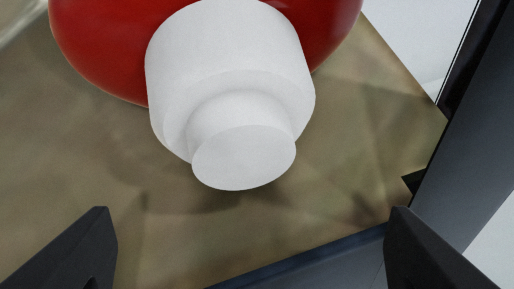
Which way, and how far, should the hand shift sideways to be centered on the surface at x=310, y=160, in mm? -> Right 19mm
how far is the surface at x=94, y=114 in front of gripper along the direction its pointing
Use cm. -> ~6.4cm
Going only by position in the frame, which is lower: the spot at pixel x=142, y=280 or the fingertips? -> The spot at pixel x=142, y=280
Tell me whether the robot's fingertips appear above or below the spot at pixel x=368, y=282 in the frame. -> Above
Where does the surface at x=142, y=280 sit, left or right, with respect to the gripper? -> Left
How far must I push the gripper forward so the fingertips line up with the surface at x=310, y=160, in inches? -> ~1.8in
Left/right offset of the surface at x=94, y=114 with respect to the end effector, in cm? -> Left 5.6cm
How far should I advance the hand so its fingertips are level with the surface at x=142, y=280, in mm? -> ~7mm
